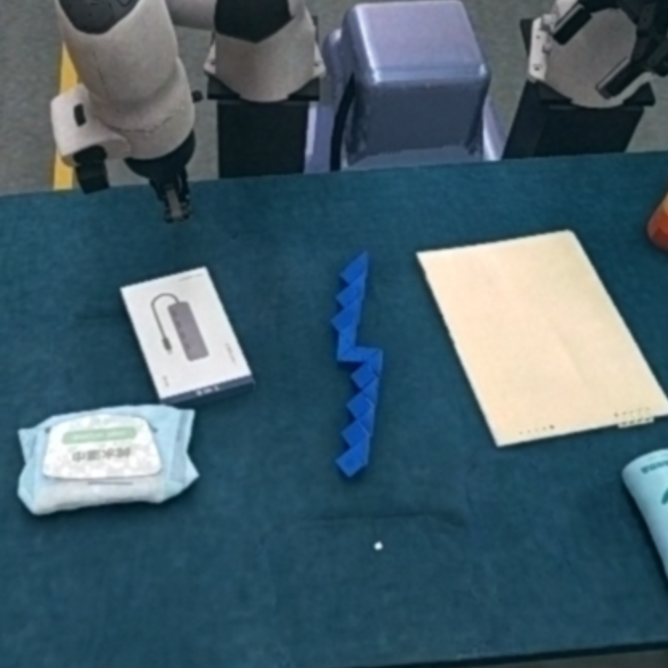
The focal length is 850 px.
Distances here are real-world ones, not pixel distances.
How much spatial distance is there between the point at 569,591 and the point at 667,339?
37.4 centimetres

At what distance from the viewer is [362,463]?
0.926m

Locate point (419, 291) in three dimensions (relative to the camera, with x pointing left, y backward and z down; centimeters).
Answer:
(-10.7, -112.2, -5.2)

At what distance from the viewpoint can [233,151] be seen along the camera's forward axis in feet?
4.582

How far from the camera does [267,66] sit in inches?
50.90

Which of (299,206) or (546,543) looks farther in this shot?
(299,206)

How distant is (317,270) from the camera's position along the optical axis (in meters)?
1.130

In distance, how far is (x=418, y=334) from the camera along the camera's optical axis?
1078mm

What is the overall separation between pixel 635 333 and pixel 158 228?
0.623 meters

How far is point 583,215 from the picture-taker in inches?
48.42

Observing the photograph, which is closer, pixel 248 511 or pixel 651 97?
pixel 248 511

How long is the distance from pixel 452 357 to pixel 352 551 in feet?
0.949

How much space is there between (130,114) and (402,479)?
478 mm

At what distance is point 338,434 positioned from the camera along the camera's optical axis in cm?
97.8

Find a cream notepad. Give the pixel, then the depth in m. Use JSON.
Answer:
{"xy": [558, 338], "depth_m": 1.085}

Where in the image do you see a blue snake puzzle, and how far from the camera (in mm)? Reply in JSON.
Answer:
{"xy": [368, 378], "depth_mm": 992}

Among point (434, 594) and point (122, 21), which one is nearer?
point (122, 21)

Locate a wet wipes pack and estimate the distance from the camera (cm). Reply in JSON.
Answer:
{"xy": [148, 471], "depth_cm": 87.3}

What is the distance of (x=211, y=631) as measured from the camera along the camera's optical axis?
82.1 centimetres

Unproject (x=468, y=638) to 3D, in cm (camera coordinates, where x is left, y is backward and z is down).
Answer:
(-13.3, -84.5, 30.3)
